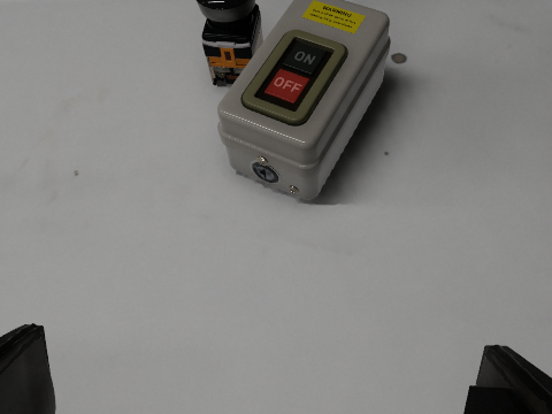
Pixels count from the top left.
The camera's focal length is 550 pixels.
Of the grey switch box located at (298,148) and the spot at (489,62), the more distant from the viewpoint is the spot at (489,62).
Between the spot at (308,52) and the spot at (121,107), the one that lies farther from the camera is the spot at (121,107).
The Euclidean distance from the spot at (489,62) to the grey switch box located at (298,148) measures 15.3 centimeters.
Measured from the camera, the spot at (284,25) is 28.4 centimeters away.
The 3D distance between the spot at (284,25) and the spot at (121,107) comes to 11.5 centimeters.
